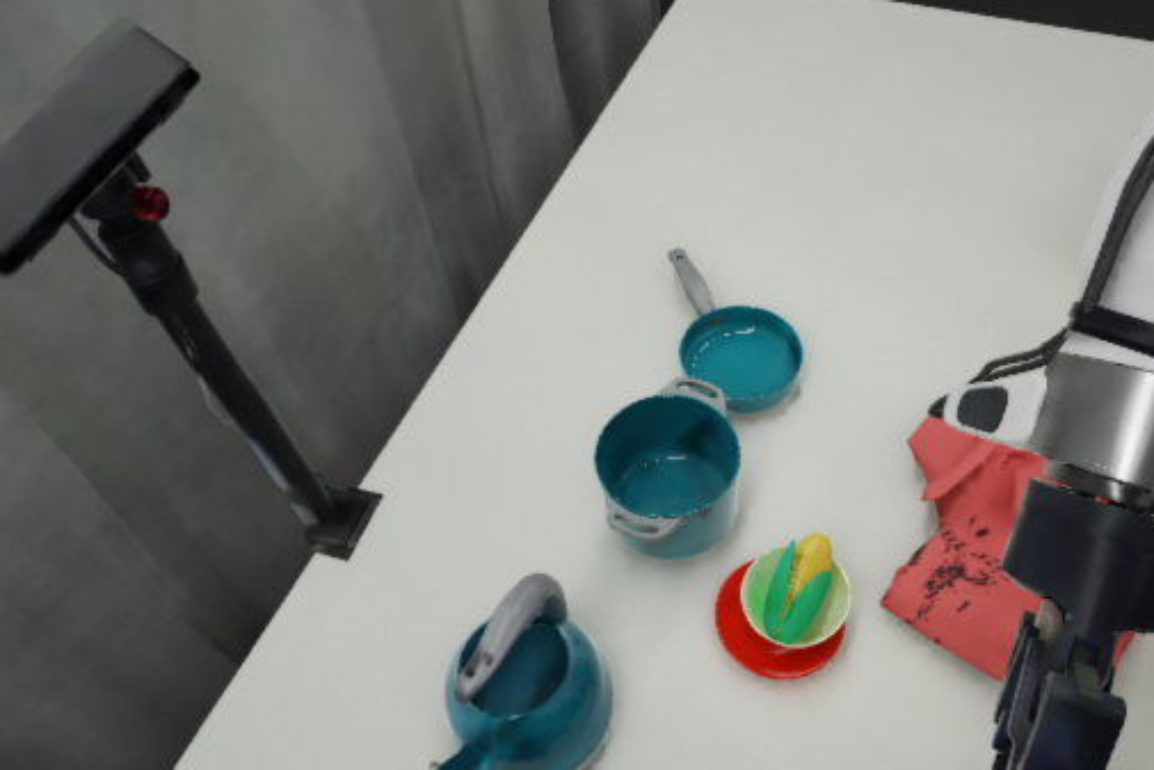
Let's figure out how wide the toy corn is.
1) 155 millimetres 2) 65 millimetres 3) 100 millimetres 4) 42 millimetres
4)

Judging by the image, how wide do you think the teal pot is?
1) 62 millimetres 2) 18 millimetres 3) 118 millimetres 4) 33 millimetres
3)

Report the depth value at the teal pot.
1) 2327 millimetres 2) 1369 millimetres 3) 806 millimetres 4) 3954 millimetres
3)

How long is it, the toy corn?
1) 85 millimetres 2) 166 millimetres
1)

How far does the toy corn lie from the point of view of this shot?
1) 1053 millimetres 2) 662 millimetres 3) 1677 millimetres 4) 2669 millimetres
2)

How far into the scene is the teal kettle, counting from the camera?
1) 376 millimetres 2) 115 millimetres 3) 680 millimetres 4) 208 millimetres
3)

